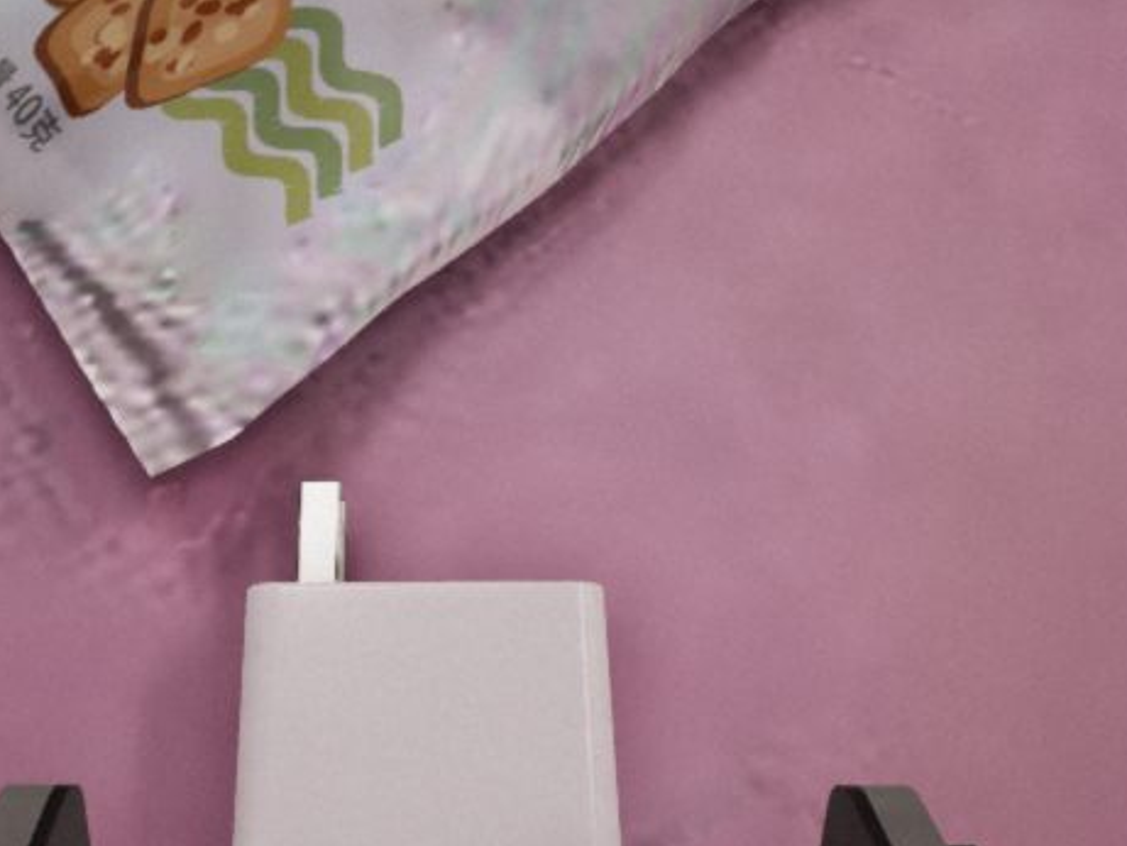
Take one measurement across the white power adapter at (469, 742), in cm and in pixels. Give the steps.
True size: about 4.9 cm
Edge pixels: (239, 742), (613, 742)
Size in pixels = 613 - 239 = 374 px
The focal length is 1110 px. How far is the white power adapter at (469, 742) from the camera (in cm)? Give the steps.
Depth = focal length * true size / size in pixels = 1110 * 4.9 / 374 = 14.5 cm
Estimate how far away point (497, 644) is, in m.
0.149
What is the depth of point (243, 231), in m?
0.178
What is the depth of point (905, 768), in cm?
16.9
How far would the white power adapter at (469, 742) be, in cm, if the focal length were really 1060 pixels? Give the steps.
Depth = focal length * true size / size in pixels = 1060 * 4.9 / 374 = 13.9 cm
